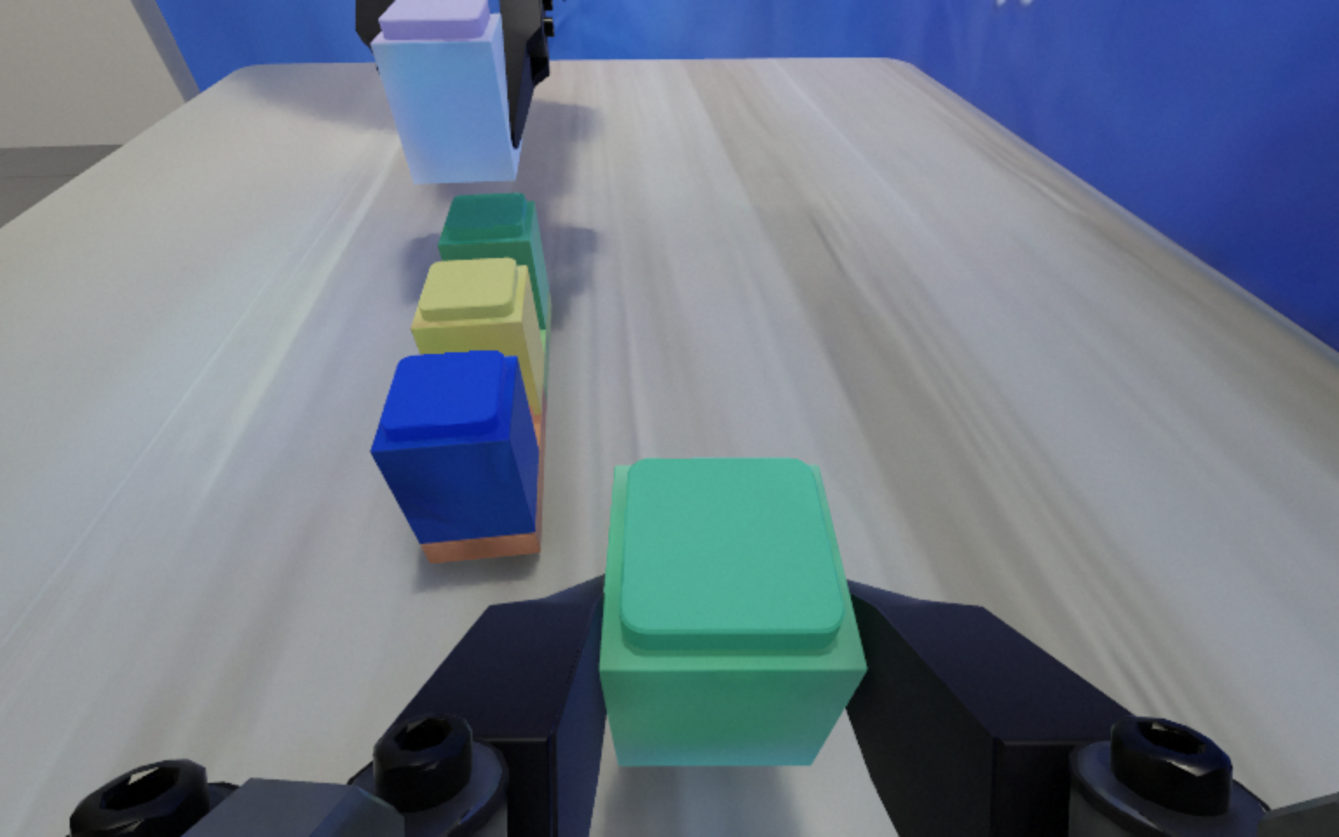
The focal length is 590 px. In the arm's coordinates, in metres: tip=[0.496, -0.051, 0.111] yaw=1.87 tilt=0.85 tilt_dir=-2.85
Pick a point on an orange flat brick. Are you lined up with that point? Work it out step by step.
Orange flat brick: at (471, 551)
Where the gripper would land, going straight down: (703, 660)
Offset right in the picture ~ -0.063 m
Offset up in the picture ~ 0.039 m
Picture right, in the arm's axes = (cos(yaw), sin(yaw)) = (cos(1.87), sin(1.87)) = (-0.295, 0.956)
Picture up, in the arm's axes = (-sin(yaw), cos(yaw)) = (-0.956, -0.295)
Move = offset right * picture right + offset up * picture up = -0.063 * (-0.295, 0.956) + 0.039 * (-0.956, -0.295) = (-0.019, -0.072) m
New position = tip + move = (0.496, -0.051) + (-0.019, -0.072) = (0.477, -0.123) m
Length of the move = sqrt((-0.019)**2 + (-0.072)**2) = 0.074 m
Lined up (within 0.02 m)? 0.074 >= 0.02, so no
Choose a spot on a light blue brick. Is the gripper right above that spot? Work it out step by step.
Light blue brick: at (447, 100)
Where the gripper would land, going straight down: (703, 660)
Offset right in the picture ~ -0.070 m
Offset up in the picture ~ 0.132 m
Picture right, in the arm's axes = (cos(yaw), sin(yaw)) = (cos(1.87), sin(1.87)) = (-0.295, 0.956)
Picture up, in the arm's axes = (-sin(yaw), cos(yaw)) = (-0.956, -0.295)
Move = offset right * picture right + offset up * picture up = -0.070 * (-0.295, 0.956) + 0.132 * (-0.956, -0.295) = (-0.106, -0.106) m
New position = tip + move = (0.496, -0.051) + (-0.106, -0.106) = (0.390, -0.157) m
Length of the move = sqrt((-0.106)**2 + (-0.106)**2) = 0.150 m
Lined up (within 0.02 m)? 0.150 >= 0.02, so no
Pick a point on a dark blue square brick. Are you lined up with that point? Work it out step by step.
Dark blue square brick: at (462, 483)
Where the gripper would land, going straight down: (703, 660)
Offset right in the picture ~ -0.058 m
Offset up in the picture ~ 0.040 m
Picture right, in the arm's axes = (cos(yaw), sin(yaw)) = (cos(1.87), sin(1.87)) = (-0.295, 0.956)
Picture up, in the arm's axes = (-sin(yaw), cos(yaw)) = (-0.956, -0.295)
Move = offset right * picture right + offset up * picture up = -0.058 * (-0.295, 0.956) + 0.040 * (-0.956, -0.295) = (-0.021, -0.067) m
New position = tip + move = (0.496, -0.051) + (-0.021, -0.067) = (0.475, -0.118) m
Length of the move = sqrt((-0.021)**2 + (-0.067)**2) = 0.070 m
Lined up (within 0.02 m)? 0.070 >= 0.02, so no
